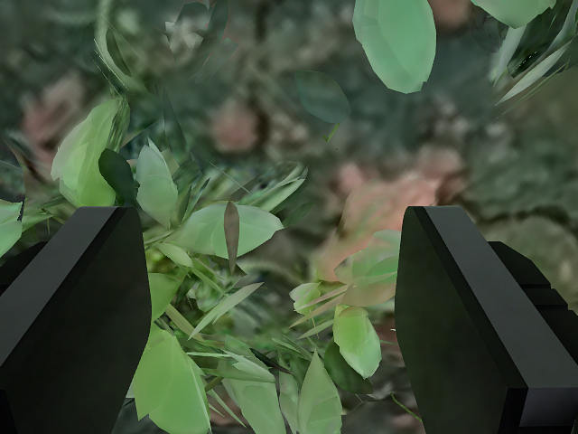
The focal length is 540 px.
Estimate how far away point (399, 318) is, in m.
0.079
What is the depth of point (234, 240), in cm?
9.2
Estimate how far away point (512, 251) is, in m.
0.069
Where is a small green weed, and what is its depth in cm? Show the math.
Position in the image: (397, 59)
Endpoints: (363, 47), (435, 47)
Size in pixels = 435 - 363 = 72 px
Real size ≈ 1.5 cm
Depth = focal length * real size / size in pixels = 540 * 1.5 / 72 = 11.2 cm
